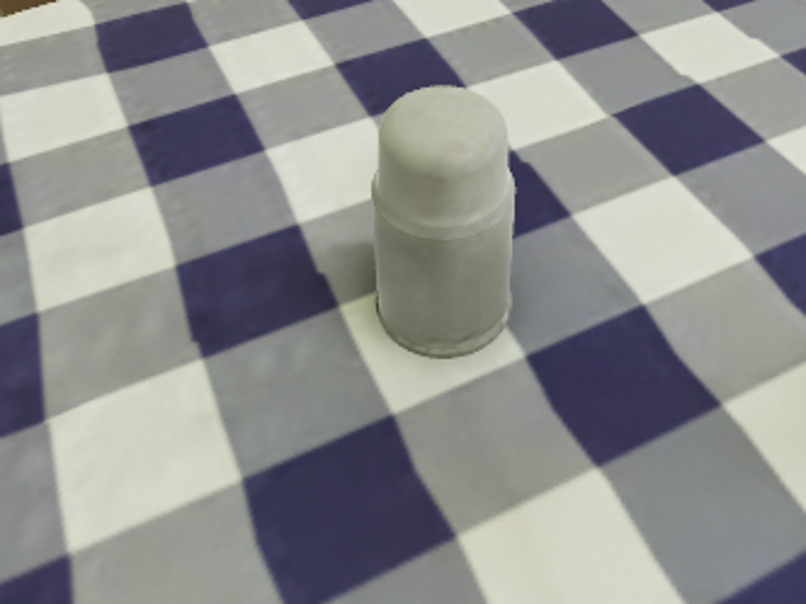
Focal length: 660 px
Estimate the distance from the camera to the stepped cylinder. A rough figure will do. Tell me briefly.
It's about 6 inches away.
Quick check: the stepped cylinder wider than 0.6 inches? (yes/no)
yes
